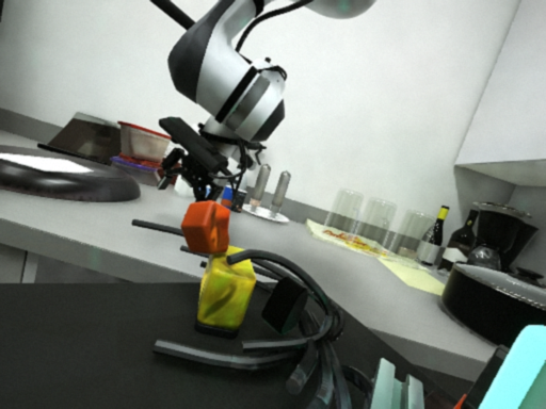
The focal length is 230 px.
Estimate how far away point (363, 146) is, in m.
1.103
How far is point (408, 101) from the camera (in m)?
1.077
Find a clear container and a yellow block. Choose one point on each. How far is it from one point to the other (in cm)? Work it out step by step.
Clear container: pixel (420, 241), depth ≈ 87.1 cm
Yellow block: pixel (217, 300), depth ≈ 17.2 cm
Offset in the image plane ≈ 59.8 cm
Depth offset = 87.1 - 17.2 = 69.9 cm
Distance = √(offset in the image plane² + depth offset²) = √(59.8² + 69.9²) = 92.0 cm
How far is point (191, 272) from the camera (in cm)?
36.3
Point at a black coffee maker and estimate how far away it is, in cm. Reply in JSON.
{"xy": [504, 238], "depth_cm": 96.7}
